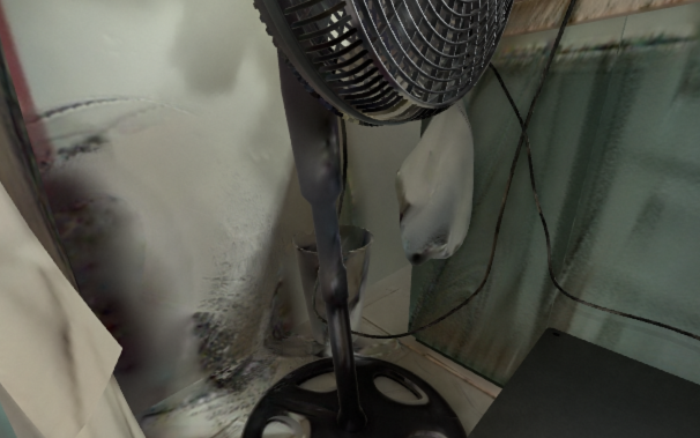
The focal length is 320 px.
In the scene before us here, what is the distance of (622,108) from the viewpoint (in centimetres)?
55.0

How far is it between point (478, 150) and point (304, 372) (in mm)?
724

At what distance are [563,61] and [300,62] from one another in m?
0.511

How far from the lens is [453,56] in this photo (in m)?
0.391

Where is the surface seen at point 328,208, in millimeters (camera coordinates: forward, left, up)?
(530, 38, 15)

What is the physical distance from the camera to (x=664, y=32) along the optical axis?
0.504 m

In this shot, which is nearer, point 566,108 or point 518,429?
point 518,429

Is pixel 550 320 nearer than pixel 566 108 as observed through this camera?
No

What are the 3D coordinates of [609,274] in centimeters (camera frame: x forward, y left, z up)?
(60.5, -46.9, -10.4)

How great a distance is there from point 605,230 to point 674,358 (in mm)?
242

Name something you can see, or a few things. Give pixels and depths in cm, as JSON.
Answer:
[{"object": "white plastic bag", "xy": [430, 220], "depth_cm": 69.3}, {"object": "black pedestal fan", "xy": [345, 420], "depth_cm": 66.0}]

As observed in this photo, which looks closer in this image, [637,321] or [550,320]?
[637,321]

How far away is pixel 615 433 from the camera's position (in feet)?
1.462

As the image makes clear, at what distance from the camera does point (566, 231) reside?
638 millimetres

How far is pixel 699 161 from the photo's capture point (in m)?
0.504

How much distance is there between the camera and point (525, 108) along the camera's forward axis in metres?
0.643

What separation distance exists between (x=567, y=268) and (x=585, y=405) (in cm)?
25.3

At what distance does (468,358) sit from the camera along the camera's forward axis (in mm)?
856
